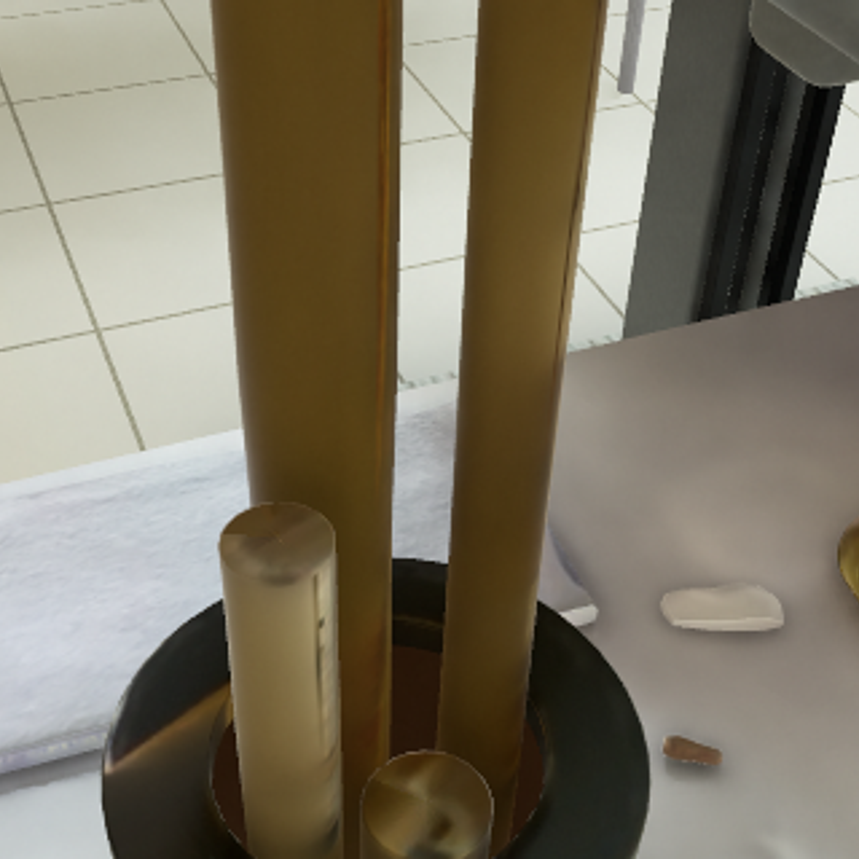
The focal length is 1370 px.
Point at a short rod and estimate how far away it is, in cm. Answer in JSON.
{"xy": [264, 575], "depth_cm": 29.2}
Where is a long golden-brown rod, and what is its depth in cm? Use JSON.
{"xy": [487, 707], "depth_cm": 37.9}
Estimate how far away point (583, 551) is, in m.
0.66
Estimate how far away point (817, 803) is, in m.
0.55
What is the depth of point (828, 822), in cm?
54.7
